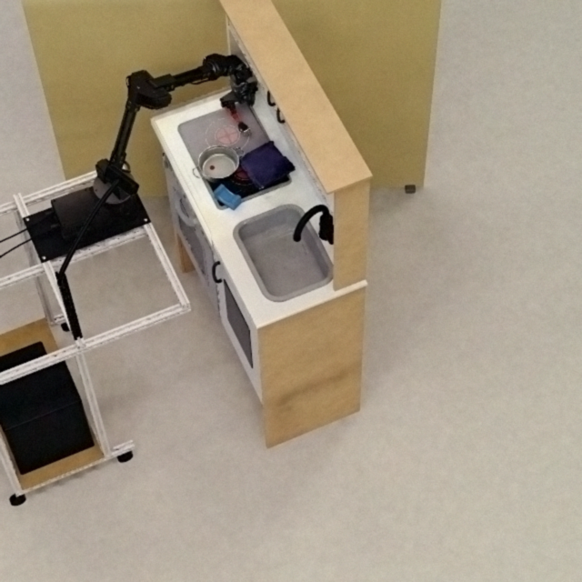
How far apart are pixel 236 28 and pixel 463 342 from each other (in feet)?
4.156

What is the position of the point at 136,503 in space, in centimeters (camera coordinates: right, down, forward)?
(-40.4, 55.7, 405.5)

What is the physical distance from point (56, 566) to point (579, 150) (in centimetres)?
195.6

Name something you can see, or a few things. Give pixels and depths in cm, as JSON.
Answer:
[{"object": "blue block", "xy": [230, 199], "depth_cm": 369.3}, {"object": "toy kitchen door", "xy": [247, 348], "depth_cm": 380.4}, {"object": "purple folded cloth", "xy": [264, 159], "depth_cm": 375.9}, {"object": "toy oven door", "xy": [197, 247], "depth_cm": 397.2}, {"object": "silver metal pot", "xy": [216, 157], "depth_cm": 378.1}]

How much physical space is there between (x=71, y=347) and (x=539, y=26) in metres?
2.074

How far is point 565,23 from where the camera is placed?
4871 millimetres

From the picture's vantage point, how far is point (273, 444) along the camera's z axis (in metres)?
4.119

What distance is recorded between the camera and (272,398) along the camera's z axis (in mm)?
3896

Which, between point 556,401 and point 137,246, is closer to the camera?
point 556,401

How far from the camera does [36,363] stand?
3.542m

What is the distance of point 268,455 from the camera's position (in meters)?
4.120

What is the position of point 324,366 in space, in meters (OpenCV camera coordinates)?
(0.083, 0.188, 3.871)

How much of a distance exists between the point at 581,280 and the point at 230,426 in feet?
3.559

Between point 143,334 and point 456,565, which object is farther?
point 143,334

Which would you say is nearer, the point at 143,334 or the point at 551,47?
the point at 143,334

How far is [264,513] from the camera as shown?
13.235 ft

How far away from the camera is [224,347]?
168.93 inches

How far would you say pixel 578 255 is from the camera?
4426mm
